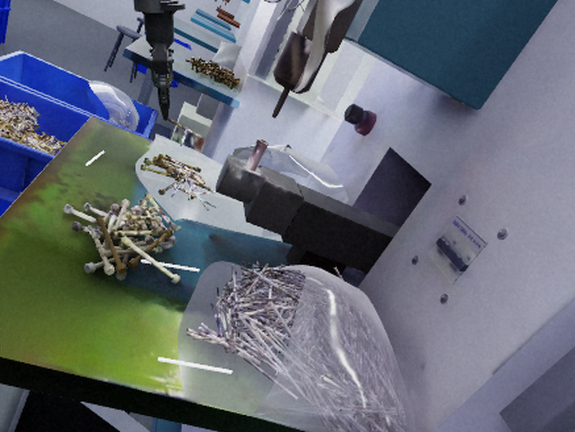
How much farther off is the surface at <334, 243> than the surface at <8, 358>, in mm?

328

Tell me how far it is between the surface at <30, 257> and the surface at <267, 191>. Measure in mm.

303

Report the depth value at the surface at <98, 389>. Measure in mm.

337

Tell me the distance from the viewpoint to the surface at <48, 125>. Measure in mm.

1357

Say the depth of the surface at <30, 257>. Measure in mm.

422

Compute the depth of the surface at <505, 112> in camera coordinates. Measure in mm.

509

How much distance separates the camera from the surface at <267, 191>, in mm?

588

